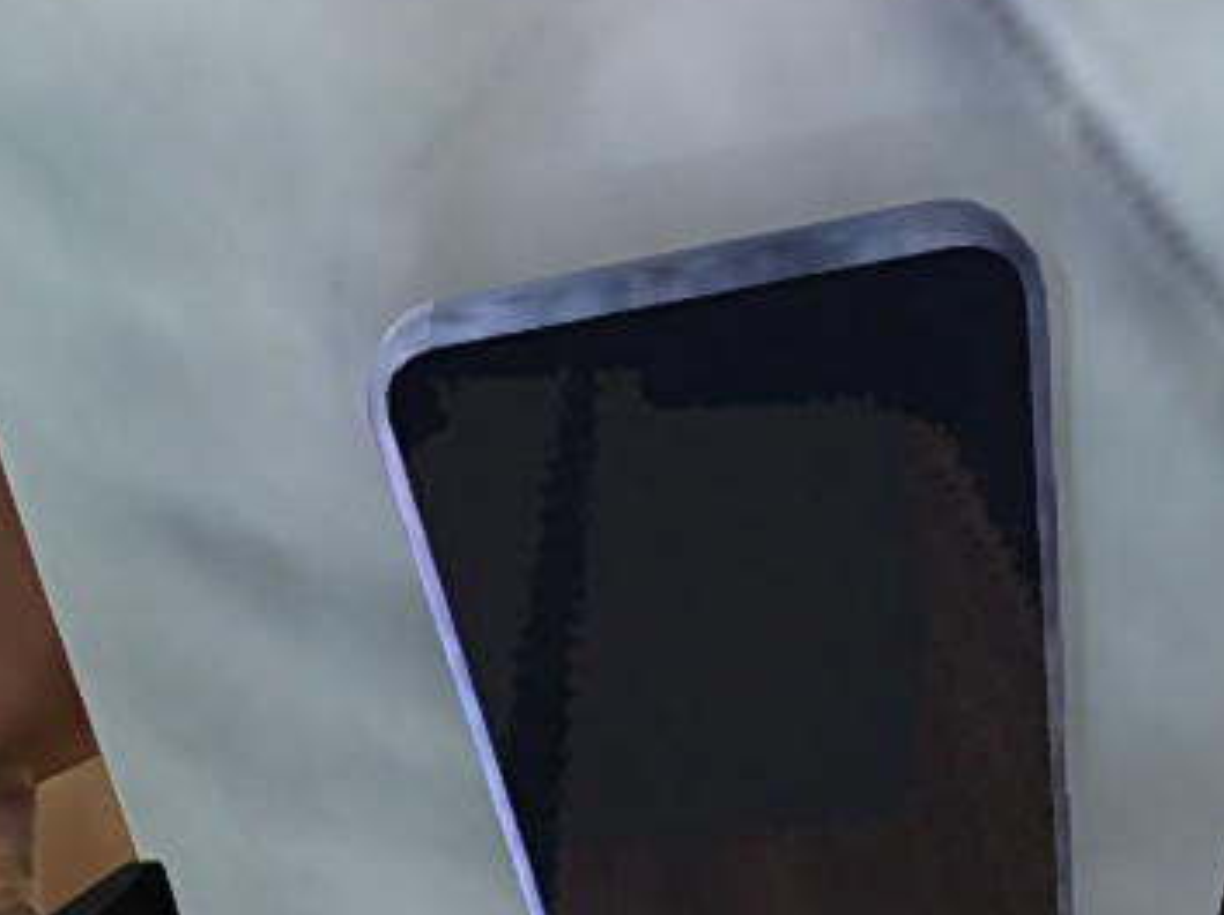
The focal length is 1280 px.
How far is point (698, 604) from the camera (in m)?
0.157
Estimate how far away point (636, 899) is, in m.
0.182
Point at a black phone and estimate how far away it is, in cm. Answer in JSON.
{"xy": [757, 660], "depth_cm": 16.1}
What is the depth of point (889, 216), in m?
0.139
